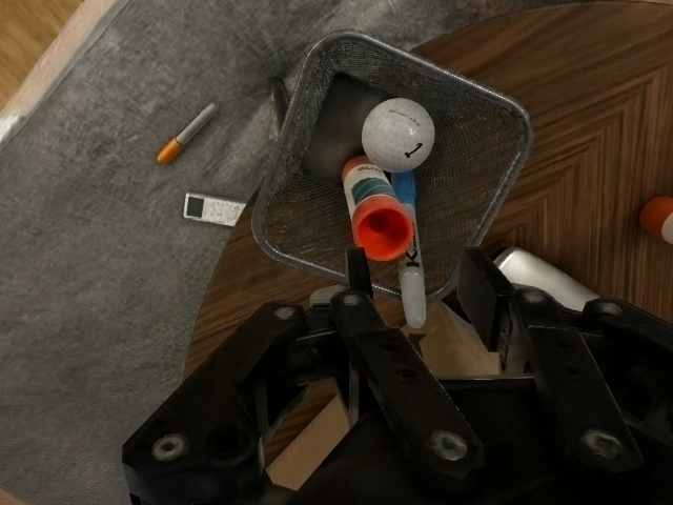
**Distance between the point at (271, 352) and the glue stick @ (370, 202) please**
11.4 centimeters

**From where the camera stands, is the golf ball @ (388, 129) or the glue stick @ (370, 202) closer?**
the glue stick

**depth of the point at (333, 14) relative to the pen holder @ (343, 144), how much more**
38.7 centimeters

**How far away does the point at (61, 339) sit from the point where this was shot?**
91.9 centimeters

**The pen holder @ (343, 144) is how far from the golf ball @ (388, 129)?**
4.9 centimeters

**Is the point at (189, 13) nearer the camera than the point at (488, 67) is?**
no

